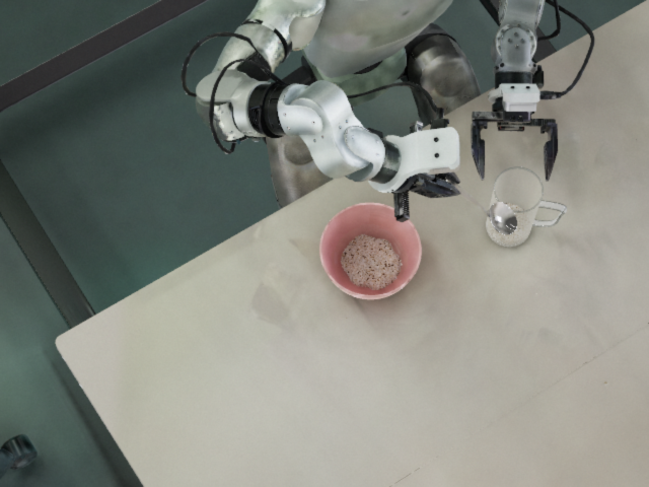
Q: Range to the pink bowl located at (403, 234)?
A: roughly 2.46 m
Q: Range to the silver spoon located at (507, 226)?
A: roughly 2.30 m
Q: Range to the grains located at (363, 267)?
A: roughly 2.45 m
